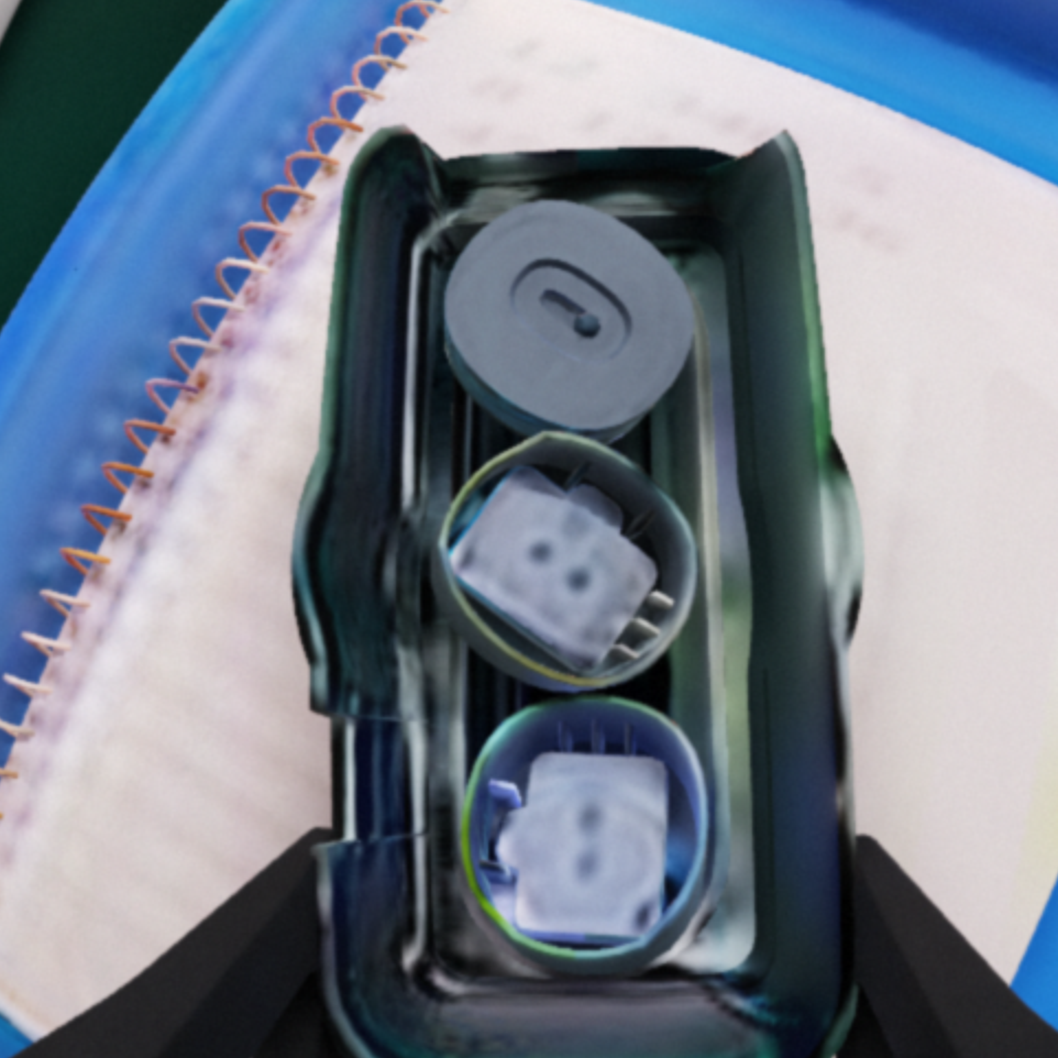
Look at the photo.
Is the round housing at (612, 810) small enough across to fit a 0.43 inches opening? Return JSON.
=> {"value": false}
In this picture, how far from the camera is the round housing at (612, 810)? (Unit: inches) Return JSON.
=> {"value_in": 4.1}
